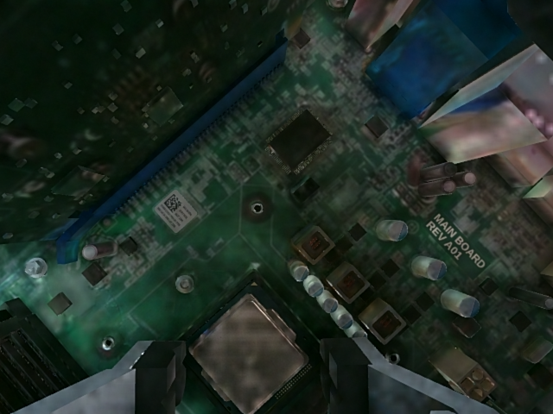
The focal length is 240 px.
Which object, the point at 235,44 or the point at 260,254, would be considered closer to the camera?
the point at 235,44

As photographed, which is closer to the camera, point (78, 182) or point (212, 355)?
point (78, 182)

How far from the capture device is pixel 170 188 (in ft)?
0.296

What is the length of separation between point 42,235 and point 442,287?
0.138m

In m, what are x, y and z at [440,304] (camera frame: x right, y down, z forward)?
(0.061, 0.037, 0.097)

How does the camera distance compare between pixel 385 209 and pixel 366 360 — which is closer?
pixel 366 360

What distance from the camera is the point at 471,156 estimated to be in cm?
8.9

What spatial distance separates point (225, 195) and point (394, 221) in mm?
61

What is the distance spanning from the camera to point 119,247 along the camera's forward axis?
8.8 cm

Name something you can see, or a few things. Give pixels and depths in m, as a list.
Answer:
- cpu [240, 342]: 0.083 m

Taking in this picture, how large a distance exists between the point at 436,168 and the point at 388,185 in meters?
0.016

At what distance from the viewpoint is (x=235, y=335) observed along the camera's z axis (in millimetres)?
83

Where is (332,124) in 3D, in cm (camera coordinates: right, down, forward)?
(2.1, -3.2, 9.6)

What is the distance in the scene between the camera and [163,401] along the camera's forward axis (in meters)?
0.063

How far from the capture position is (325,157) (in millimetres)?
95

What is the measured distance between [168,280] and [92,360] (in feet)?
0.134

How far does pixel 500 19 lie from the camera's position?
0.070 meters

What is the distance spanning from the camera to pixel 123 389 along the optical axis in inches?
2.28
